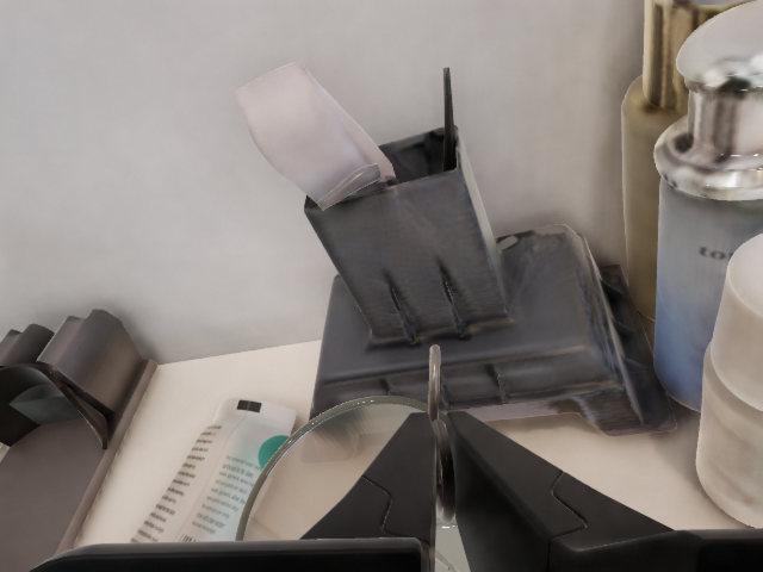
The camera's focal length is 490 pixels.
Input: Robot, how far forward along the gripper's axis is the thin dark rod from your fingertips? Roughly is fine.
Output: 4 inches.
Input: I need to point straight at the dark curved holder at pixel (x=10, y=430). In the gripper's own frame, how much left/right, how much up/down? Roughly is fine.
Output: 11 inches left / 5 inches down.
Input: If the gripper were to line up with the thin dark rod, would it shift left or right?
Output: Right.
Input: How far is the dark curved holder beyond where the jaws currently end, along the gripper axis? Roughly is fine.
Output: 9 inches.
